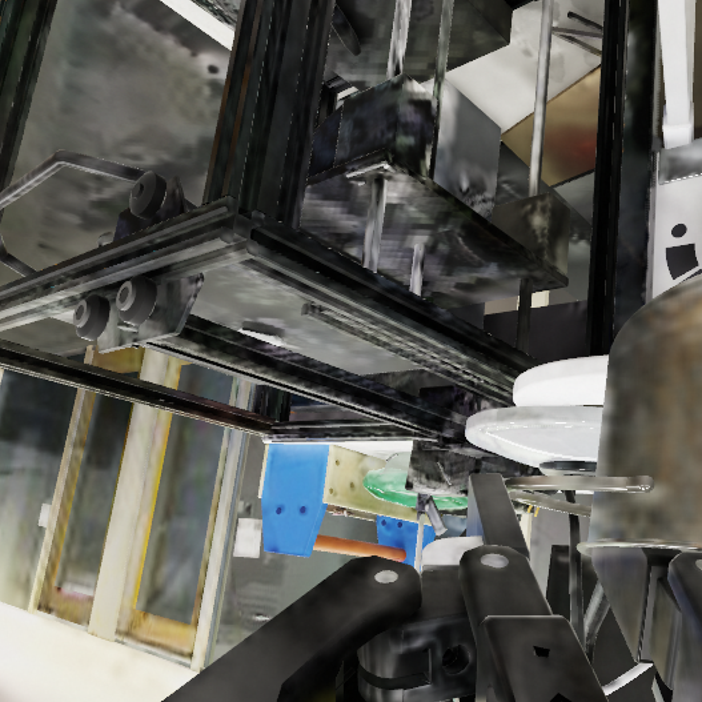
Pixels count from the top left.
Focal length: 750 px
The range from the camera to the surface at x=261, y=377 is 44.9 cm.
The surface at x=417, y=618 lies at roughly 11.6 cm from the camera.
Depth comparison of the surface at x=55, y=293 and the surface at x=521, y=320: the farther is the surface at x=521, y=320.
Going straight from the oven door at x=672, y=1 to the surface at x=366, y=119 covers 21.9 cm.
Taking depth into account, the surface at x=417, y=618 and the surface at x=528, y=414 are 23.5 cm apart.
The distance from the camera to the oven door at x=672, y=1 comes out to 23.4 cm.
